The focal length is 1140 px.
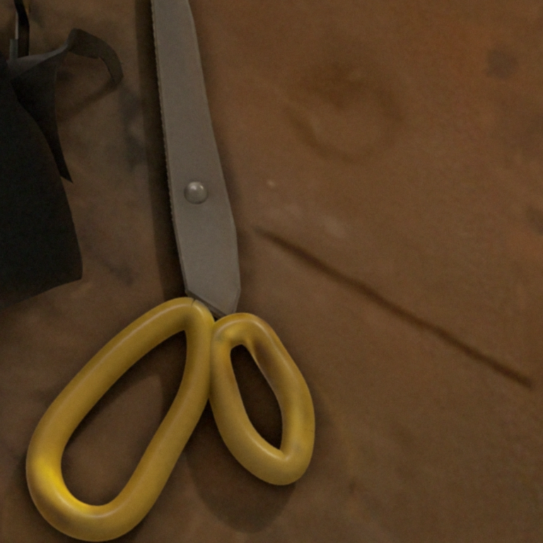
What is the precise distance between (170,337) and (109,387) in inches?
1.13

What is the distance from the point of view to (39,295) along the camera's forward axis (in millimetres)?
394

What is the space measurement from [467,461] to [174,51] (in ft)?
0.597

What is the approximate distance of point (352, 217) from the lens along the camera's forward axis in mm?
415

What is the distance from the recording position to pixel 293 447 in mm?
369

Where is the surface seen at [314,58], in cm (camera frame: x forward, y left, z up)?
(43.7, -1.6, 8.2)

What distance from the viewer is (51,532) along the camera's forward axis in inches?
14.43

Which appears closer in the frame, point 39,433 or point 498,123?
point 39,433

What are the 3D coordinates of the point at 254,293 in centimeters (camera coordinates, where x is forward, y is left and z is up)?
(40.1, 0.6, -0.8)

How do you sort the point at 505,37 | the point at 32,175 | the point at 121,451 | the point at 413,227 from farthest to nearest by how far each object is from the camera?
the point at 505,37 > the point at 413,227 > the point at 121,451 > the point at 32,175

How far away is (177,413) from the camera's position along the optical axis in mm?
370

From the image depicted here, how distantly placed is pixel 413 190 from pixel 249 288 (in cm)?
7.3

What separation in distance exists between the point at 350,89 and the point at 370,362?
10.8 centimetres

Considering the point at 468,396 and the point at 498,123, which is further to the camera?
the point at 498,123

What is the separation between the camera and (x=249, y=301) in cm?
40.0

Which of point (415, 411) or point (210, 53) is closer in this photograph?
point (415, 411)

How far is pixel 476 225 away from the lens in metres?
0.418

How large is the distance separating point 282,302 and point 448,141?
0.091 m

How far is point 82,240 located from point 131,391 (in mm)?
58

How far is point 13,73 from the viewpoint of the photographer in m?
0.366

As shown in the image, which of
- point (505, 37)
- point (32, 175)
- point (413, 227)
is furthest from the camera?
point (505, 37)

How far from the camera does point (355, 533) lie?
1.231 feet

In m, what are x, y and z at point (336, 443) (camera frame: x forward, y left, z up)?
(0.385, -0.022, -0.058)
